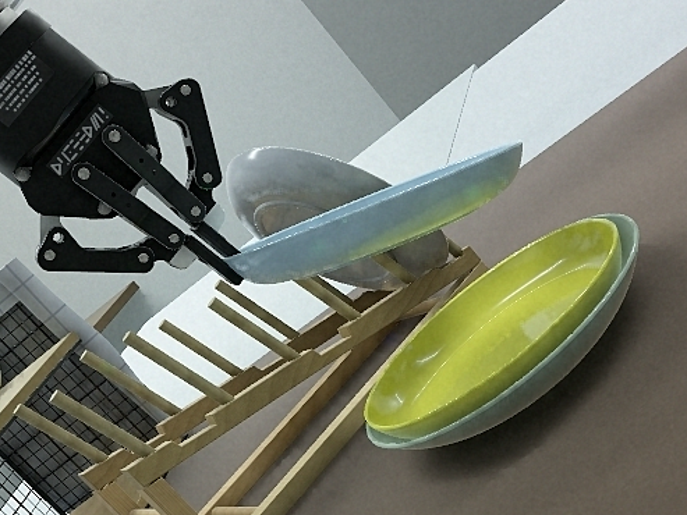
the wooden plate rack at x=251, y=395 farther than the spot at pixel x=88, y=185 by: 153 mm.
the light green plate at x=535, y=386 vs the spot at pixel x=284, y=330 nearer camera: The light green plate at x=535, y=386.
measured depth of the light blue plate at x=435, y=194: 581 mm.
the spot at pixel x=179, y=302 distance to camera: 2051 mm.
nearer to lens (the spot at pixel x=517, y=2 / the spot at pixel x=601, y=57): The spot at pixel x=601, y=57.
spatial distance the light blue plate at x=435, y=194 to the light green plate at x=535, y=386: 110 mm.
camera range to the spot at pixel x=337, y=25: 2553 mm.
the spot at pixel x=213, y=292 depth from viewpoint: 1845 mm.
